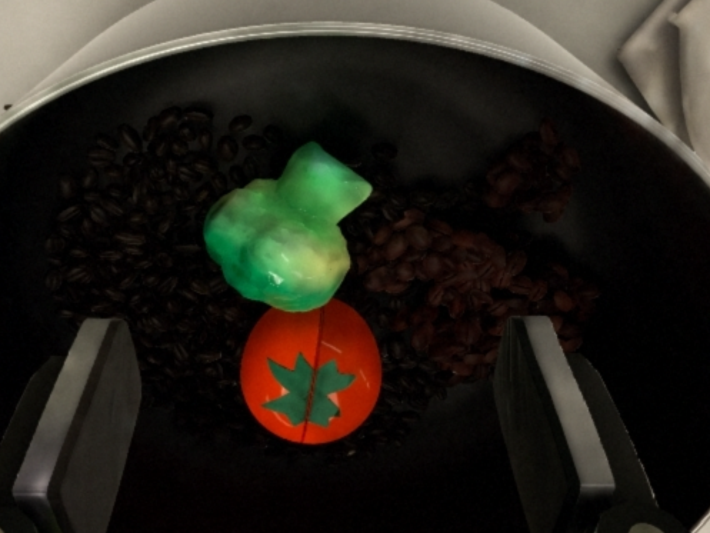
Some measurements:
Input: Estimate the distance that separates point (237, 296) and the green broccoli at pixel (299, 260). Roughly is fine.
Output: about 8 centimeters
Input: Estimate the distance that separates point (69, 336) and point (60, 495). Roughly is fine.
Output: about 20 centimeters
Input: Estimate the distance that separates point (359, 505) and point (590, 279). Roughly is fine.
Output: about 15 centimeters
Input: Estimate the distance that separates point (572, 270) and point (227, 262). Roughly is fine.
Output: about 14 centimeters
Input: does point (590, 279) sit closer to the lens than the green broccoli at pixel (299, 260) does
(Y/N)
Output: N
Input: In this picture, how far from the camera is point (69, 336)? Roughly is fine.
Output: about 27 centimeters
